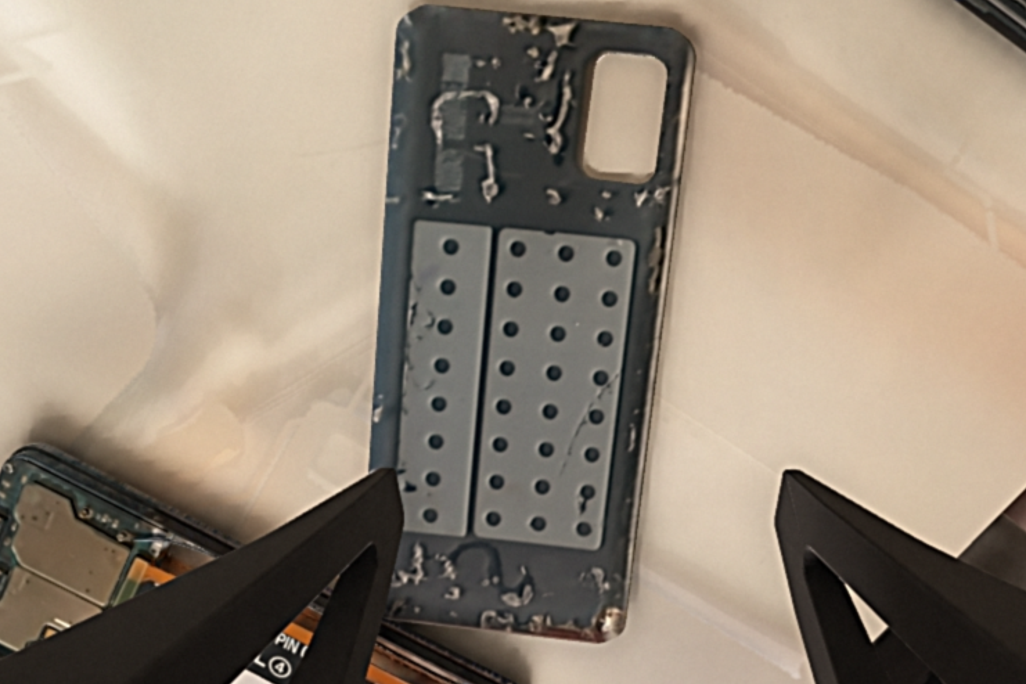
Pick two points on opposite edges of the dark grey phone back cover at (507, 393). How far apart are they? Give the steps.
Actual size ≈ 16.0 cm
Edges: (481, 629), (549, 15)
Size in the image = sqrt((549 - 481)^2 + (629 - 15)^2) = 618 px
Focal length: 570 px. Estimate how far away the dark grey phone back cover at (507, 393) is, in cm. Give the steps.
Distance from the camera = focal length * actual size / size in the image = 570 * 16.0 / 618 = 14.8 cm
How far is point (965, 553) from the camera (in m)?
0.686
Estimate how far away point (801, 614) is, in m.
0.100
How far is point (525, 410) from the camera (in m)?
0.149
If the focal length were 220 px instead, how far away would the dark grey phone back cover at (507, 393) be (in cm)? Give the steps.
Distance from the camera = focal length * actual size / size in the image = 220 * 16.0 / 618 = 5.7 cm
